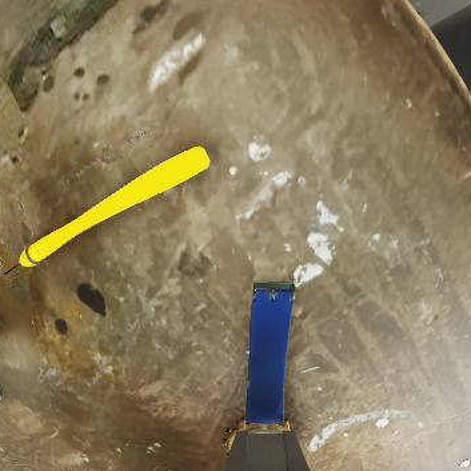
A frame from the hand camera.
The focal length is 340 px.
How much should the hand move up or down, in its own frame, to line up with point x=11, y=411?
Shift 2.2 centimeters down.
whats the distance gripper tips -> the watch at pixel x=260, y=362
My estimate: 4.5 centimeters.
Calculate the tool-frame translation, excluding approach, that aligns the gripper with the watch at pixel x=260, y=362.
Go 0.2 centimeters left and 3.4 centimeters up.
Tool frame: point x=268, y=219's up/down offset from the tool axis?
Offset is 9.7 centimeters up.
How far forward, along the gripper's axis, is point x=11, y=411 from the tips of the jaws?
About 5.2 centimeters, forward only.
